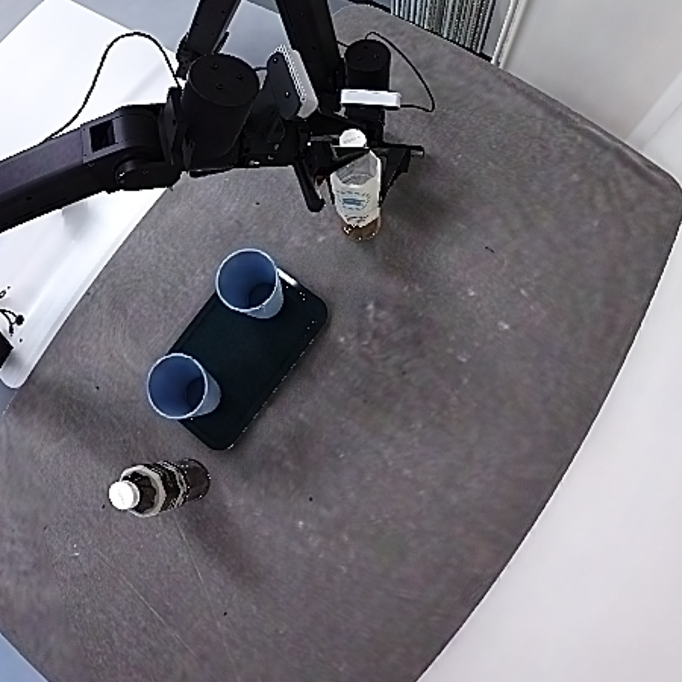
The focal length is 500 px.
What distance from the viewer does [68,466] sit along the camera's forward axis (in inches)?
27.35

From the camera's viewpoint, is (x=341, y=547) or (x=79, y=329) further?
(x=79, y=329)

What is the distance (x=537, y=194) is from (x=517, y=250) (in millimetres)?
108

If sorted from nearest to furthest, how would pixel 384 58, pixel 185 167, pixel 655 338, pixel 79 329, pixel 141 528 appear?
pixel 185 167 → pixel 384 58 → pixel 655 338 → pixel 141 528 → pixel 79 329

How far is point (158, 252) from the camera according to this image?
2.454 ft

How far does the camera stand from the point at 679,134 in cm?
95.4

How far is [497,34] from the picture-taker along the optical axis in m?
1.498

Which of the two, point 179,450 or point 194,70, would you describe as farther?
point 179,450

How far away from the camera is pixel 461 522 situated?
2.139 feet

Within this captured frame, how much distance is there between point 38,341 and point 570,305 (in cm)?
85.7

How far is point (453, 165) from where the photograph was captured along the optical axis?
746 millimetres

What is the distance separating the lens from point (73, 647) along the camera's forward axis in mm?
640

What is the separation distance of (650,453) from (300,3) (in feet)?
2.159

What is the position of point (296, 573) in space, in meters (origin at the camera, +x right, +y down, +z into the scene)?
(-0.066, 0.331, 0.652)

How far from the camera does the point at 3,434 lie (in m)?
0.709

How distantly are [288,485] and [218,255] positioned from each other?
1.173 ft

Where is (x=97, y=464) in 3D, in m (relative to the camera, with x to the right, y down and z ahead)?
(-0.374, 0.200, 0.693)
